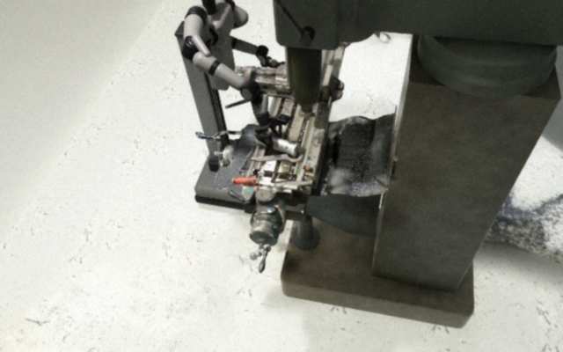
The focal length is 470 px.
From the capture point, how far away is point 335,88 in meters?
2.135

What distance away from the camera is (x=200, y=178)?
9.860ft

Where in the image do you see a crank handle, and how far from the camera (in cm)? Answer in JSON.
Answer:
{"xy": [204, 136], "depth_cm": 216.9}

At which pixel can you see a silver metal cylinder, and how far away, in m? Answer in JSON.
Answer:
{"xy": [287, 145], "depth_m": 1.897}

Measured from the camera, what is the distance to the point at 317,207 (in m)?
2.293

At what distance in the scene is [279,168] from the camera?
1890 millimetres

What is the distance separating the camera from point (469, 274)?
248.2 centimetres

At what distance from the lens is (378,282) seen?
8.151 ft

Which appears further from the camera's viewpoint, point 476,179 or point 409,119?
point 476,179

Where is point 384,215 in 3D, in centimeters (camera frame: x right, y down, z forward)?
(45.2, 17.1, 204.0)

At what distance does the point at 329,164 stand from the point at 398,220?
15.47 inches

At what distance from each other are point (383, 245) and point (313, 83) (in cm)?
93.6

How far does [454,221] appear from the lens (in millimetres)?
1943

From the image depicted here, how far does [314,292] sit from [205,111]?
1.170 meters

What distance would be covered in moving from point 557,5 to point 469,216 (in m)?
0.903

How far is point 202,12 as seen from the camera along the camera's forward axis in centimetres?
197.7

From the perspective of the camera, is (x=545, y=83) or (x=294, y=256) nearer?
(x=545, y=83)

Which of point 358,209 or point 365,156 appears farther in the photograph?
point 358,209

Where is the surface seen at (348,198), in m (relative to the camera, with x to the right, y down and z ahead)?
(0.314, 0.105, 2.177)
